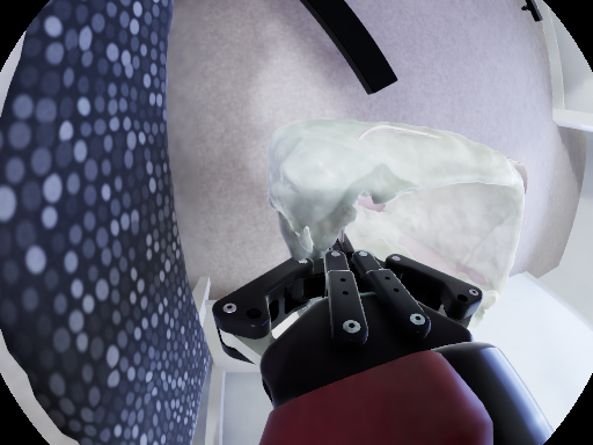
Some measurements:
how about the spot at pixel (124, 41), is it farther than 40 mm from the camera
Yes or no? Yes
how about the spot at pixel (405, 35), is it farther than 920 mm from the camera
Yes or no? No
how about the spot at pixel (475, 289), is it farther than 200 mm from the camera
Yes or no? No
